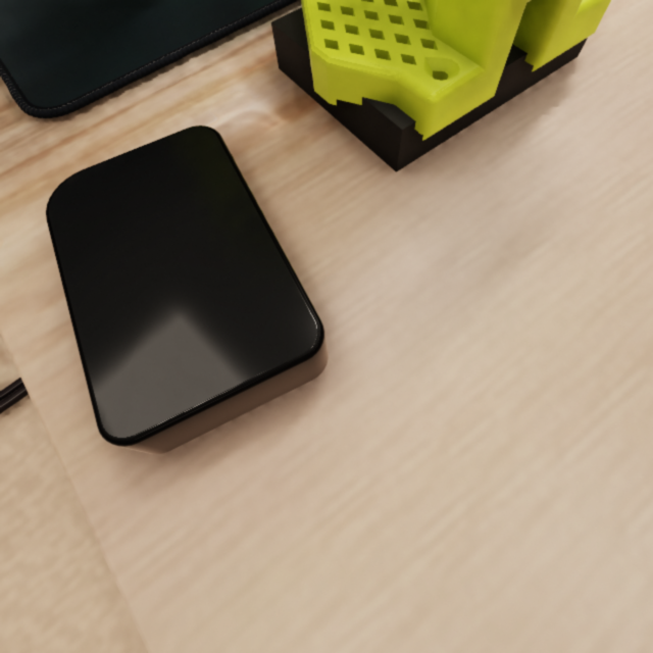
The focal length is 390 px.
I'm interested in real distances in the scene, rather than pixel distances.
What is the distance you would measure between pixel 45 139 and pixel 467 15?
16.5 cm

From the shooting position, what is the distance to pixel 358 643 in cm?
8.9

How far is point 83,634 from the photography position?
13.0 cm

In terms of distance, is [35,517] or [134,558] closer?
[134,558]

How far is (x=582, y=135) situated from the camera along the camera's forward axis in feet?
0.481

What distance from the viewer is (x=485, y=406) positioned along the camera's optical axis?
0.108 metres

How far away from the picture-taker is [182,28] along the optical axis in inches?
7.14

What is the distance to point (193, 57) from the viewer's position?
178mm

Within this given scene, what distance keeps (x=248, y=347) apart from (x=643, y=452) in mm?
105

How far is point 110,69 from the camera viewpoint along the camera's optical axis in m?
0.172

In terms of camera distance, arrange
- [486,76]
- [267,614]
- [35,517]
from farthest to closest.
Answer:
[35,517], [486,76], [267,614]

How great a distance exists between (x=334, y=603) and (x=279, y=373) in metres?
0.055

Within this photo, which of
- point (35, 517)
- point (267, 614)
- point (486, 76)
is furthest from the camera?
point (35, 517)

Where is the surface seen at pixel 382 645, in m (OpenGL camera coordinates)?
(0.013, -0.072, -0.088)

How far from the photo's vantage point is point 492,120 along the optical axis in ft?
0.499

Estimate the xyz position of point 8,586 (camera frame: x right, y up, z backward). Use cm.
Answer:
(-11.1, -9.1, -13.7)

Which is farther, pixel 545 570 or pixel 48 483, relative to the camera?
pixel 48 483

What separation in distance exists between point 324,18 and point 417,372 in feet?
0.414

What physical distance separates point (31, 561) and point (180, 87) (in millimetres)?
195

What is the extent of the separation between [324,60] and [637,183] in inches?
4.55

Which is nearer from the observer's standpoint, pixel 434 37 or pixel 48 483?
pixel 434 37

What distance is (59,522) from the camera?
14.4 cm

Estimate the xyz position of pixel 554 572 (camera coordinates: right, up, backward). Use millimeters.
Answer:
(54, -58, -92)
